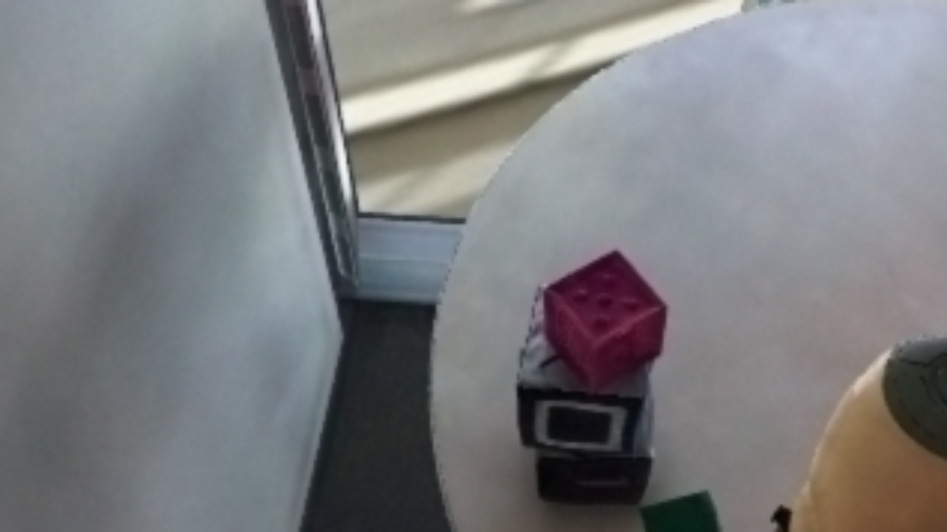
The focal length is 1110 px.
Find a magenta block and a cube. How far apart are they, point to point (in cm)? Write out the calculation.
Magenta block: at (610, 297), depth: about 67.1 cm
Cube: at (595, 473), depth: about 76.9 cm
Offset in the image plane: about 12.4 cm
Depth offset = 76.9 - 67.1 = 9.8 cm
Straight-line distance = sqrt(offset in the image plane^2 + depth offset^2) = sqrt(12.4^2 + 9.8^2) = 15.8 cm
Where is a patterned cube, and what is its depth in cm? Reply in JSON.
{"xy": [560, 396], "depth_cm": 69.8}
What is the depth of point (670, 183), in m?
1.009
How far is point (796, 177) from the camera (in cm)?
101.3
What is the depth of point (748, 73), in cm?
109.9
